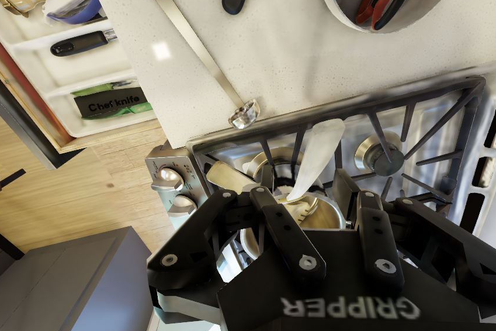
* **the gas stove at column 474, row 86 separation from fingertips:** 39.9 centimeters
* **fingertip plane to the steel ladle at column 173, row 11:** 20.4 centimeters
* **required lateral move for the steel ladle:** left
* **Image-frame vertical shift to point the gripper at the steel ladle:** up
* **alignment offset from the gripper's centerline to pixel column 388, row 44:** right 17.0 centimeters / up 12.1 centimeters
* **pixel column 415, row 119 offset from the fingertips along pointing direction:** 32.0 centimeters
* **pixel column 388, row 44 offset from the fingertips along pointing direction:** 25.4 centimeters
